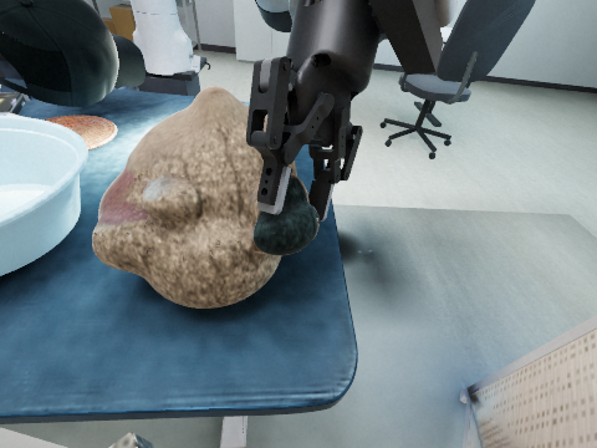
- How much distance separates the camera from the point at (207, 331)? Round it.
- 29 cm
- How much distance separates the camera from the black cap at pixel (87, 66)? Round it.
- 44 cm
- How much distance separates the camera from the point at (18, 125)? Round it.
- 39 cm
- How much distance separates the camera from the point at (117, 86)? Round it.
- 53 cm
